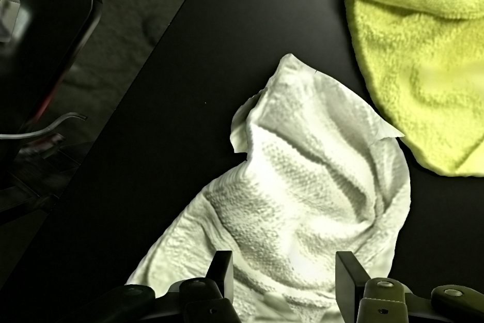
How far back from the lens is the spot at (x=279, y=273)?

~35 centimeters.

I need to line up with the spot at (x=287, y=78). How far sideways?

Right by 1 centimeter.

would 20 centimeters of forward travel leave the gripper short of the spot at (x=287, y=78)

Nope.

